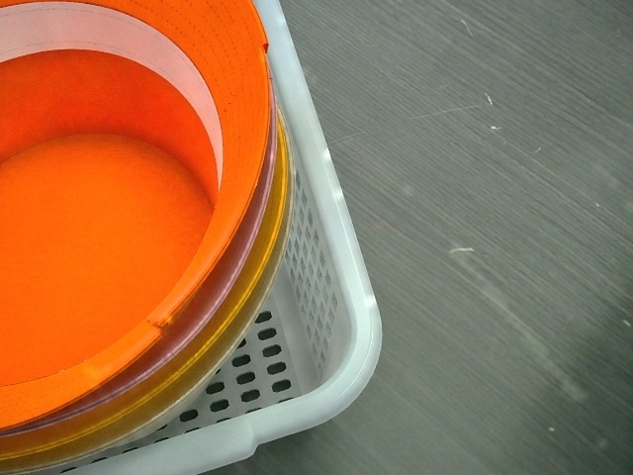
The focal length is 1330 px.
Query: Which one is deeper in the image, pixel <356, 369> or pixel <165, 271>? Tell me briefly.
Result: My answer is pixel <165, 271>.
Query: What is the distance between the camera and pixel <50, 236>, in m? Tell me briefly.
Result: Approximately 0.634 m.
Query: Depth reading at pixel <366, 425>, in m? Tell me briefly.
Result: Somewhere near 0.631 m.
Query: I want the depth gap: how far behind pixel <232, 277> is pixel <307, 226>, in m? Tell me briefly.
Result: 0.103 m more distance.
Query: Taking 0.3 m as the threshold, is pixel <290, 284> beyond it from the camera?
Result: Yes
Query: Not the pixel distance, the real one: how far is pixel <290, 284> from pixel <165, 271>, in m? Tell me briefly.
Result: 0.071 m
